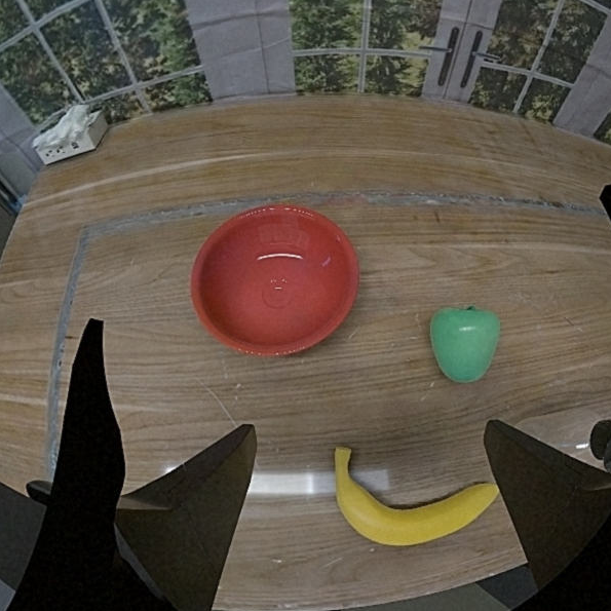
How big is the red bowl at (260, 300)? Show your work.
Real size ~ 16.1 cm
Opposite edges: (189, 280), (359, 280)
Size in the image = 359 - 189 = 170 px
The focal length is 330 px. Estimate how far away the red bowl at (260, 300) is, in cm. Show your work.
Distance from the camera = focal length * real size / size in the image = 330 * 16.1 / 170 = 31.3 cm
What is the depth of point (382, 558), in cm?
26.0
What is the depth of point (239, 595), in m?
0.23
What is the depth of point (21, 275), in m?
0.33
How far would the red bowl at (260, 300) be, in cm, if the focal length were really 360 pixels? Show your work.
Distance from the camera = focal length * real size / size in the image = 360 * 16.1 / 170 = 34.1 cm
